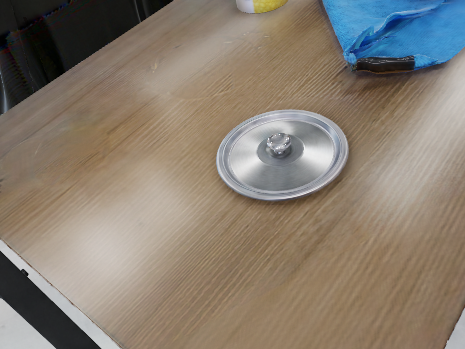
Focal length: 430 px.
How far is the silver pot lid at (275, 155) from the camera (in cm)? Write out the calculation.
Actual span ≈ 9.8 cm
Edges: (217, 155), (348, 155)
Span in pixels = 348 - 217 = 131 px
Depth = focal length × actual span / span in pixels = 430 × 9.8 / 131 = 32.2 cm
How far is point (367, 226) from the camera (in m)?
0.268
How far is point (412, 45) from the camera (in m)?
0.384
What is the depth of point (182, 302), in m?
0.256
